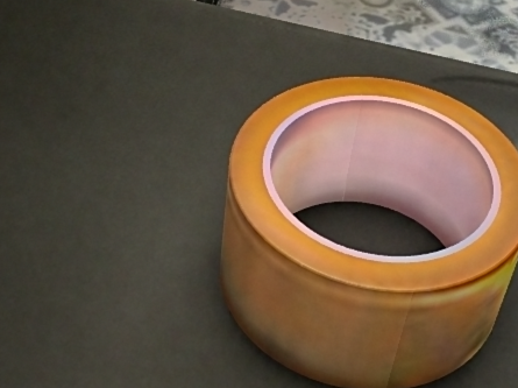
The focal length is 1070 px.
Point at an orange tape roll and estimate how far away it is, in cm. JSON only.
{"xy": [331, 302], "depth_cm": 33.1}
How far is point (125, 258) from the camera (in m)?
0.395
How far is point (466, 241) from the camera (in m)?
0.338
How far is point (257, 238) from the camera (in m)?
0.338
